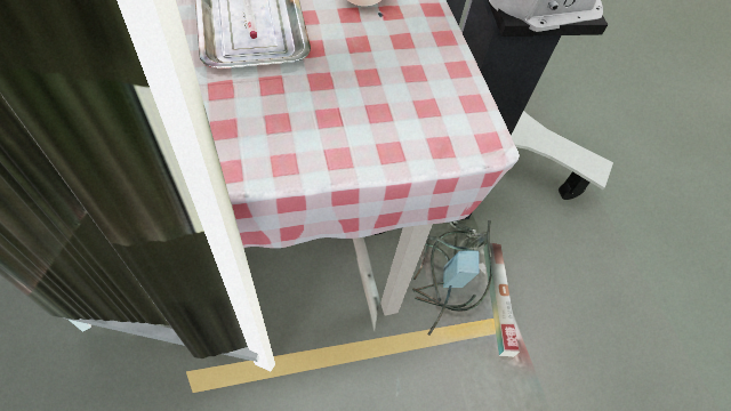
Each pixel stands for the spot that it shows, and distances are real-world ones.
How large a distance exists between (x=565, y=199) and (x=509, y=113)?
0.601 m

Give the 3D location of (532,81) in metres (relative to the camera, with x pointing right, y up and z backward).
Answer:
(0.357, 0.264, -1.080)

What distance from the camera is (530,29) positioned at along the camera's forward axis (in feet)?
3.064

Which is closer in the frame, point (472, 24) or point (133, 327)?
point (472, 24)

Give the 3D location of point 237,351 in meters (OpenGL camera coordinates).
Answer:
(-0.298, -0.338, -1.174)

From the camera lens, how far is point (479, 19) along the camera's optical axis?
1.022 metres

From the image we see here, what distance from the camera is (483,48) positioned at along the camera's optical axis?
100.8 centimetres

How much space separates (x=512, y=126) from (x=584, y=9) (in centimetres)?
31.2

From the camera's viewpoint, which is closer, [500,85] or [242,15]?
[242,15]

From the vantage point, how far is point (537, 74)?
1.064 m

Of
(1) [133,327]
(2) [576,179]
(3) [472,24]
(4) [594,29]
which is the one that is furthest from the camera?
(2) [576,179]

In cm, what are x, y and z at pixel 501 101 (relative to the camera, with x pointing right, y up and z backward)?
(30.2, 23.1, -112.1)

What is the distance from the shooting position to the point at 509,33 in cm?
94.1

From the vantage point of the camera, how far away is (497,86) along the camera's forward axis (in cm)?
107.9

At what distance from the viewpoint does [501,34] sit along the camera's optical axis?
942 millimetres

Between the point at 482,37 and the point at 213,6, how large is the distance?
20.41 inches

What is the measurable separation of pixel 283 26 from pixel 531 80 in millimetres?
531

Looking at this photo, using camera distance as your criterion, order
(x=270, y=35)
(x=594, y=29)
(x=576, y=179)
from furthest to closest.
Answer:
1. (x=576, y=179)
2. (x=594, y=29)
3. (x=270, y=35)

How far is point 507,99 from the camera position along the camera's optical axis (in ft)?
3.676

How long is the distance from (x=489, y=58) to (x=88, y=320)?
107.3 cm

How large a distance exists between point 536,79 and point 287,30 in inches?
21.02

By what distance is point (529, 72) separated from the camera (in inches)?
41.56
